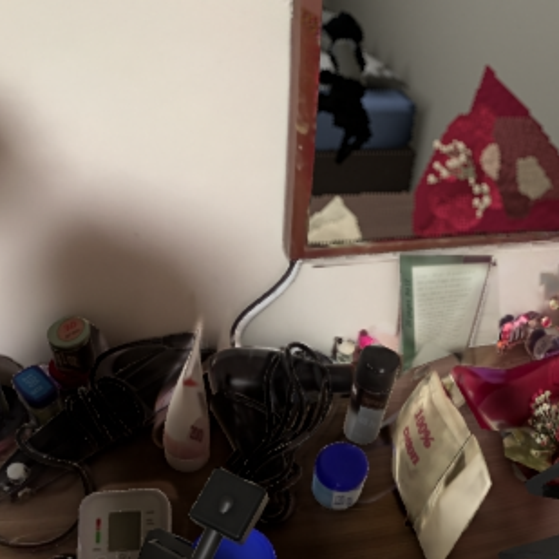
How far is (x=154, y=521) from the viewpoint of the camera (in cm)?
55.5

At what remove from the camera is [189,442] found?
618 millimetres

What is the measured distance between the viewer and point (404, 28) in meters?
0.527

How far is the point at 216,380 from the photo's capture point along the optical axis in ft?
2.252

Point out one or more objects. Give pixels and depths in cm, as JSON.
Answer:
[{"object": "black hair dryer", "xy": [254, 397], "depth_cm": 67.7}, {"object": "black hair straightener", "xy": [134, 388], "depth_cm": 68.8}]

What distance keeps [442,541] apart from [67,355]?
0.456 metres

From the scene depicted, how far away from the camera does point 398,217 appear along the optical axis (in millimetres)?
661

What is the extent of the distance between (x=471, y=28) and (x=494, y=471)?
1.645 feet

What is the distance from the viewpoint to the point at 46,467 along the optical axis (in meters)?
0.610

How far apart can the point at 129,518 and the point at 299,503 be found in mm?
190

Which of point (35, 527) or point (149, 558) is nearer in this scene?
point (149, 558)

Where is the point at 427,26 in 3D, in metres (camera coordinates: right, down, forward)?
(0.146, -0.243, 0.530)

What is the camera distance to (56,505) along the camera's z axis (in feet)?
1.967

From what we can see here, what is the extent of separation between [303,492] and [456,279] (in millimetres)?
336

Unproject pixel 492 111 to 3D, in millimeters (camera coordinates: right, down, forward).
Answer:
(230, -182, 601)

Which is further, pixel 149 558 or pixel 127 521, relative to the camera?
pixel 127 521

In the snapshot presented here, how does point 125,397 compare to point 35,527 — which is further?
point 125,397

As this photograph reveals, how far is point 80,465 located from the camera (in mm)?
646
